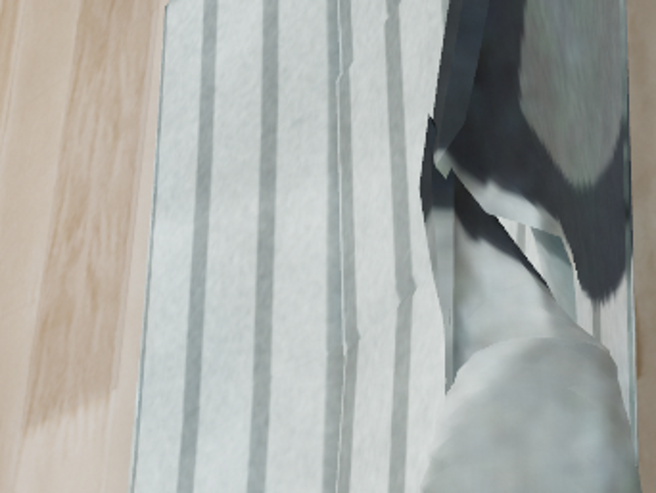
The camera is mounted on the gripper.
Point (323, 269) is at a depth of 33.8cm.
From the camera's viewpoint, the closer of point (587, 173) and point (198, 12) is point (587, 173).
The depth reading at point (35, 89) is 52.5cm.
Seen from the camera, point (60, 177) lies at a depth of 48.6cm.
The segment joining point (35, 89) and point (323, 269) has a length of 22.2cm.
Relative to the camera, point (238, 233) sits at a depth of 36.9cm.
